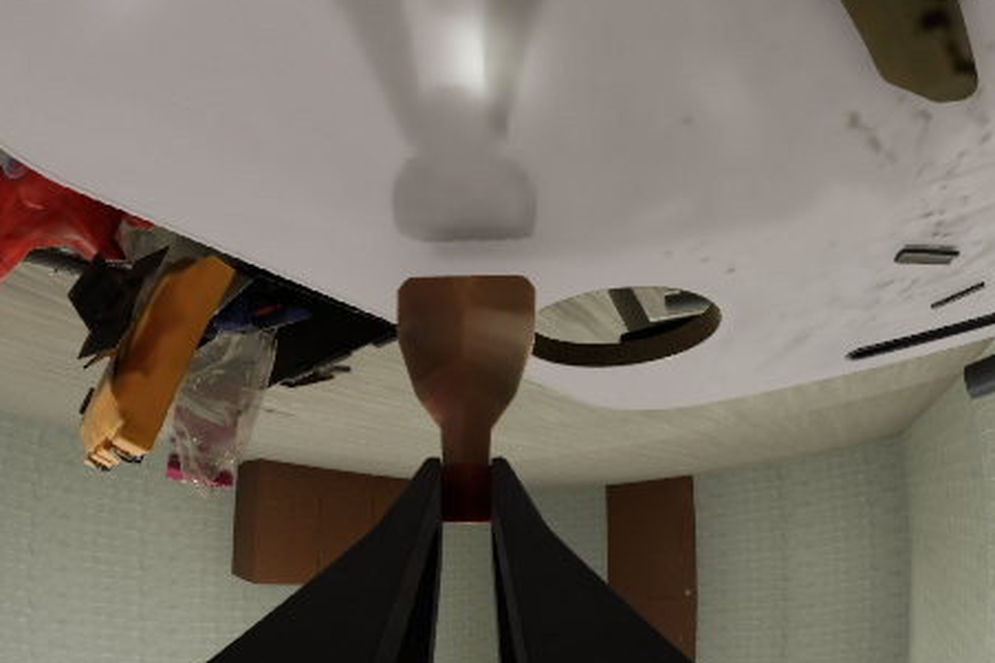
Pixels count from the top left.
est. length of the small orange bottle near (467, 324): 0.04 m.
width of the small orange bottle near (467, 324) in scene: 0.03 m.
